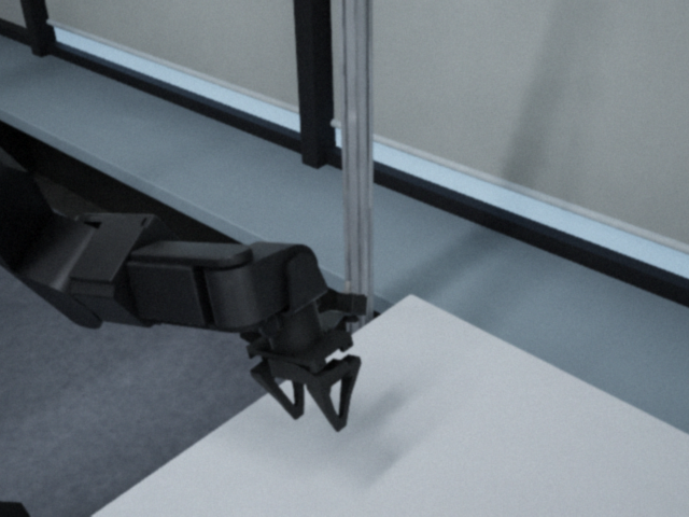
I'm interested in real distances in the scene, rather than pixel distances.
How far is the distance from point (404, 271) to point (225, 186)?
2.007ft

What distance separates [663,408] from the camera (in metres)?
1.544

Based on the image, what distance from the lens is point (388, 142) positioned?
217.6 cm

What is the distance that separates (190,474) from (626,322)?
42.00 inches

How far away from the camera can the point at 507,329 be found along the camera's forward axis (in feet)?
5.712

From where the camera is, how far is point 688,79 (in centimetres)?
159.6

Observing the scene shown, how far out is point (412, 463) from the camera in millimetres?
1021

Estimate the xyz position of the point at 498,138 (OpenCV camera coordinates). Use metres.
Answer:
(0.351, -0.273, 1.946)

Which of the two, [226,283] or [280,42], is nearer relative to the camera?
[226,283]

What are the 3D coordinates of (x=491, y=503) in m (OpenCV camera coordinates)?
(0.167, 0.278, 0.970)

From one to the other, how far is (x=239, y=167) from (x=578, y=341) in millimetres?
1083

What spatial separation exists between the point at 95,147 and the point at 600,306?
1.505m

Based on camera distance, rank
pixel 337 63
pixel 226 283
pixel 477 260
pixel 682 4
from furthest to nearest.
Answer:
1. pixel 337 63
2. pixel 477 260
3. pixel 682 4
4. pixel 226 283

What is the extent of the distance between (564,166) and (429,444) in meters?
0.993

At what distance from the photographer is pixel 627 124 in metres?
1.719

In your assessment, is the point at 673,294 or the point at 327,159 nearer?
the point at 673,294

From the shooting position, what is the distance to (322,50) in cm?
217.2

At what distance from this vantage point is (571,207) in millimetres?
1887

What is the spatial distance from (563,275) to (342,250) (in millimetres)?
502

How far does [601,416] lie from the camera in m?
1.082

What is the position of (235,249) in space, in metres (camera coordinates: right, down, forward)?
(-0.105, -0.009, 0.817)

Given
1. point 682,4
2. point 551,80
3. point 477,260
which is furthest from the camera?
point 477,260

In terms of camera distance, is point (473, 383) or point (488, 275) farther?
point (488, 275)
